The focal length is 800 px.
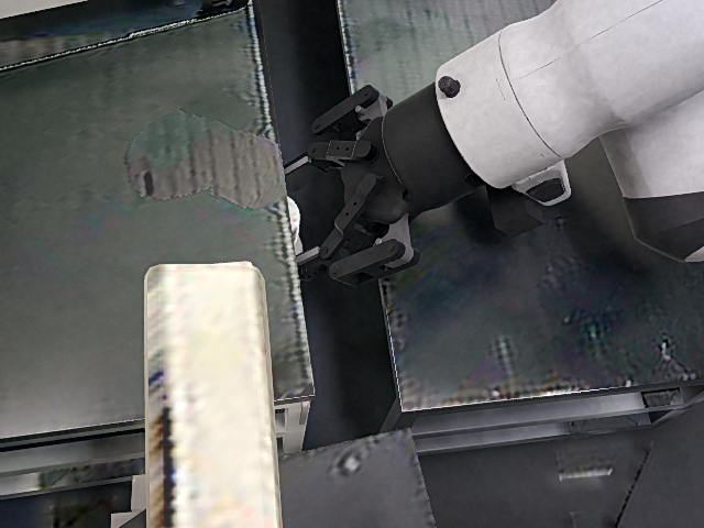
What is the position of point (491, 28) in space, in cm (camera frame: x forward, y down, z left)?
(69.3, -20.4, -12.0)

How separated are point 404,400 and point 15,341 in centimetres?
25.3

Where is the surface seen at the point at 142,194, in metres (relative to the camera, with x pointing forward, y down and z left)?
(0.565, -0.049, 0.148)

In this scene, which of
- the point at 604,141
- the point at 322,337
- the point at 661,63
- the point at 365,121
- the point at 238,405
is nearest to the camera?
the point at 238,405

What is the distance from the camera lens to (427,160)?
496 millimetres

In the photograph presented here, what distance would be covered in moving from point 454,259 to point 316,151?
0.129 metres

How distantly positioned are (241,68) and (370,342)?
0.260 metres

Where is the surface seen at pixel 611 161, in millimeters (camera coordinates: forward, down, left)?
(534, -69, -173)

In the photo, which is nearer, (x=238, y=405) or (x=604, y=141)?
(x=238, y=405)

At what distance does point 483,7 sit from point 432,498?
0.424 meters

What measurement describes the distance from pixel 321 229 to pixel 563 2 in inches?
14.31

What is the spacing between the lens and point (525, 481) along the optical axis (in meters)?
0.670

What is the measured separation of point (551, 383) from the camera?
1.803ft

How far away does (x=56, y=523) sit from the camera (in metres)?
0.618

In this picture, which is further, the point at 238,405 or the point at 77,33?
the point at 77,33

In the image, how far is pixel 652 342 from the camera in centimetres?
57.2

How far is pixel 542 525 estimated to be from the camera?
25.78 inches

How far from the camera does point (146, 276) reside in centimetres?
29.2

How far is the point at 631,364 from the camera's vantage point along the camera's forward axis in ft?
1.844

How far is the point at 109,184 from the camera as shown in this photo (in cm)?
56.5

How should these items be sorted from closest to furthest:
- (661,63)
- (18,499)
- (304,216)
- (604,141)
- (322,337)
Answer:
(661,63) < (604,141) < (18,499) < (322,337) < (304,216)

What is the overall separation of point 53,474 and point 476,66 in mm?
439

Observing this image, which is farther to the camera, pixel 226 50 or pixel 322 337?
pixel 322 337
